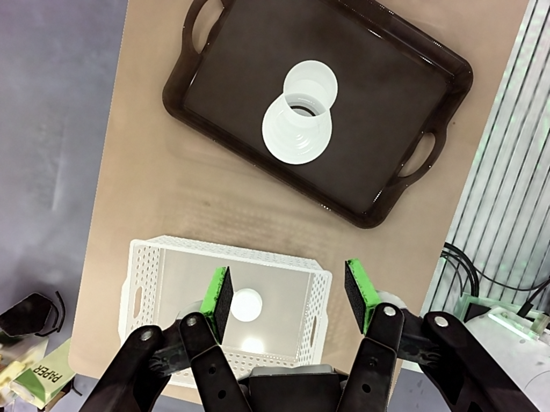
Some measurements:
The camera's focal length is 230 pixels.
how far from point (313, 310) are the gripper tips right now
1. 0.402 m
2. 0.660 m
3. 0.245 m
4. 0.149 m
3. 0.245 m
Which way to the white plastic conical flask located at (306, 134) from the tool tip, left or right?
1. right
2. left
1. right
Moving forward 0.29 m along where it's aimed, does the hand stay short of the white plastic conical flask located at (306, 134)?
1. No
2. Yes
1. No
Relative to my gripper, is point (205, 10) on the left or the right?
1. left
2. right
1. left
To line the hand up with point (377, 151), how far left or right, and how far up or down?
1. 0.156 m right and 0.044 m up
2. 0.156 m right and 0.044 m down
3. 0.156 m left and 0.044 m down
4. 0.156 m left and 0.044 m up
1. 0.156 m right and 0.044 m up
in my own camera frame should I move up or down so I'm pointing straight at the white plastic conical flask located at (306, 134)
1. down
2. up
2. up
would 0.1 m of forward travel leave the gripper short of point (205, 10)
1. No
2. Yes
2. Yes
